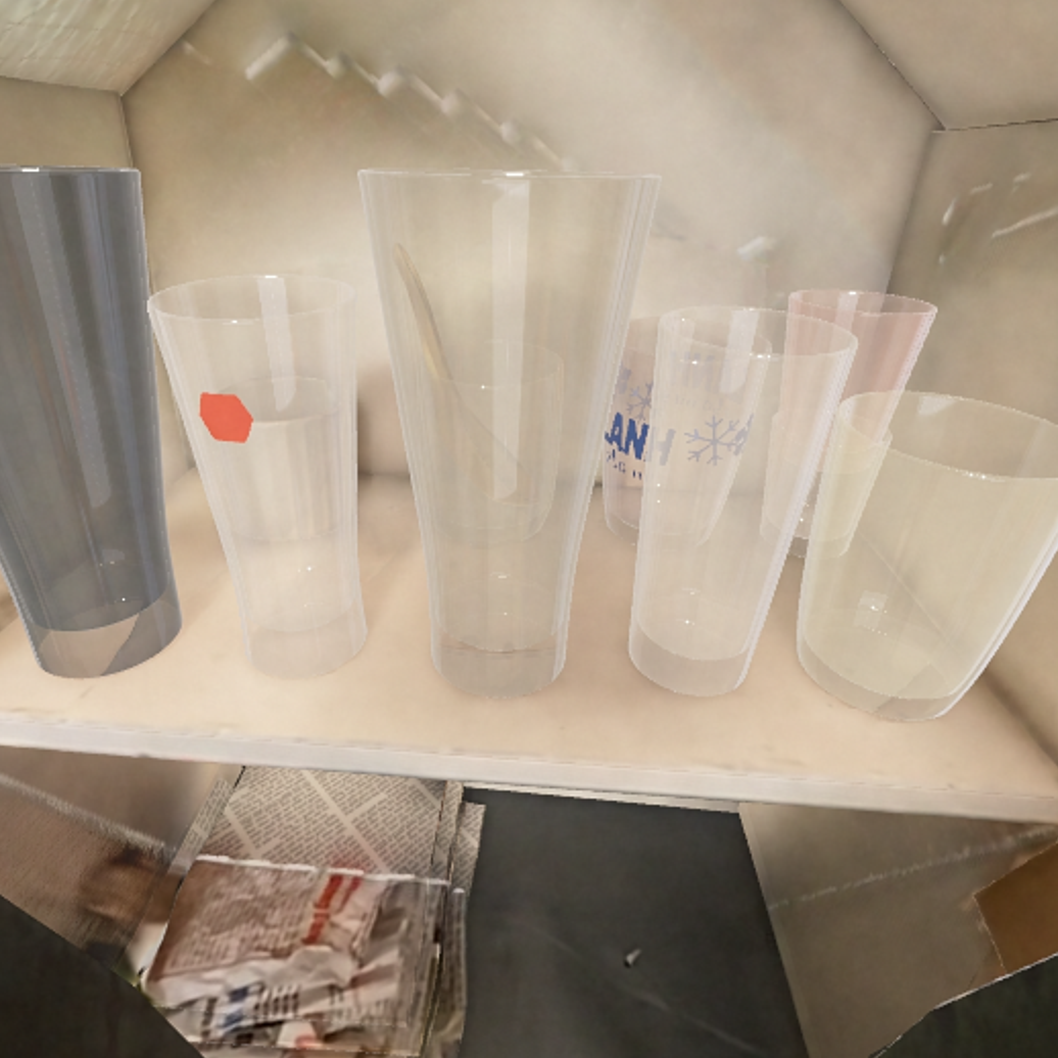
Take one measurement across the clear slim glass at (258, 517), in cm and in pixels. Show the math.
Actual span ≈ 14.4 cm
Opposite edges: (251, 275), (263, 671)
Span in pixels = √((263 − 251)² + (671 − 275)²) = 396 px
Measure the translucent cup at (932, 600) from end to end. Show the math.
Actual span ≈ 11.7 cm
Opposite edges: (906, 720), (977, 400)
Span in pixels = √((977 − 906)² + (720 − 400)²) = 328 px
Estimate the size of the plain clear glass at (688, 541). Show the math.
Actual span ≈ 13.8 cm
Opposite edges: (645, 673), (766, 308)
Span in pixels = √((766 − 645)² + (673 − 308)²) = 385 px
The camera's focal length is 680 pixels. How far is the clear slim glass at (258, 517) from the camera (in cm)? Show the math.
Distance from the camera = focal length × actual span ÷ span in pixels = 680 × 14.4 ÷ 396 = 24.7 cm
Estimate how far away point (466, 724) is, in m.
0.239
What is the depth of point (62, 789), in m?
0.326
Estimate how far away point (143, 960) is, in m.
0.398
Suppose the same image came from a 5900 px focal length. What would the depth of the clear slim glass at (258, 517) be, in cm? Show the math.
Distance from the camera = focal length × actual span ÷ span in pixels = 5900 × 14.4 ÷ 396 = 214.5 cm
